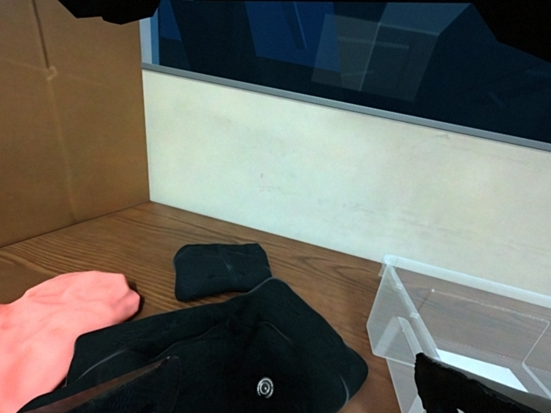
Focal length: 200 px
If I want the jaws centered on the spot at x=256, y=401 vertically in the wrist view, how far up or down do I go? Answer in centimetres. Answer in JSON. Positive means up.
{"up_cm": -10.3}

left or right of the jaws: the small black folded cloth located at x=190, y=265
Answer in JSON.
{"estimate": "left"}

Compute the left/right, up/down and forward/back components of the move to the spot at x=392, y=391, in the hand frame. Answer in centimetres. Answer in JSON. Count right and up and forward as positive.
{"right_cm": 13.7, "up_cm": -18.0, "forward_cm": 18.5}

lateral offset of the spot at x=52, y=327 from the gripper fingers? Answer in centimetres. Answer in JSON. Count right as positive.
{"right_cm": -26.6}

